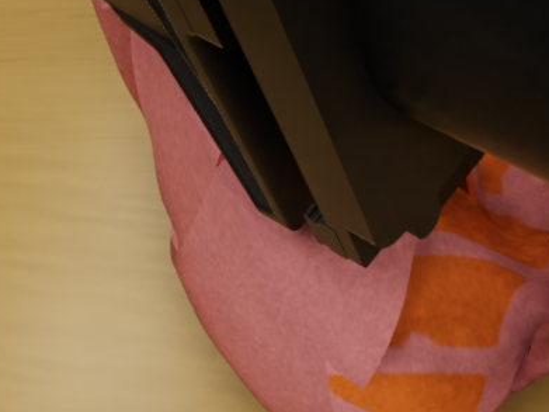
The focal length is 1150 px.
- camera-nearest of pixel (96, 304) and pixel (362, 269): pixel (362, 269)
- depth at pixel (120, 156): 12 in
- depth at pixel (469, 11): 5 in
- camera depth of pixel (118, 277): 11 in
- camera range to pixel (243, 69): 6 in
- Distance (pixel (75, 103), pixel (243, 69)): 6 in
- pixel (75, 103) distance to camera: 12 in
